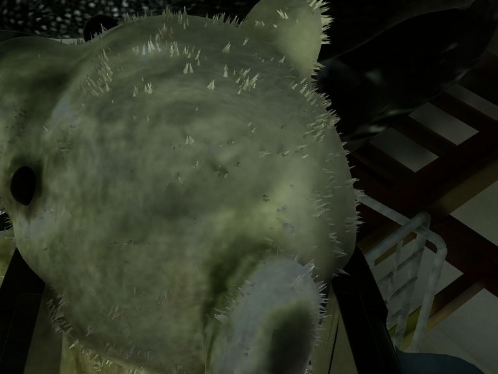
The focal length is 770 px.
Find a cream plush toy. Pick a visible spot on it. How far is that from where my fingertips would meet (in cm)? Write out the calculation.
Where the fingertips would meet: pixel (186, 274), depth ≈ 14.2 cm
Cream plush toy: pixel (203, 133), depth ≈ 11.0 cm
Forward = object depth - fingertip depth = 11.0 - 14.2 = -3.2 cm
Right of the fingertips ≈ 0.2 cm
Down from the fingertips ≈ -2.3 cm
Straight-line distance = sqrt(forward^2 + right^2 + down^2) = sqrt((-3.2)^2 + 0.2^2 + (-2.3)^2) = 3.9 cm
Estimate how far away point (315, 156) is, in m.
0.12
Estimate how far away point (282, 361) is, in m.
0.10
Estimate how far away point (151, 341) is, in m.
0.12
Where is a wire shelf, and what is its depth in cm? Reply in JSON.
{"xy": [414, 225], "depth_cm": 47.6}
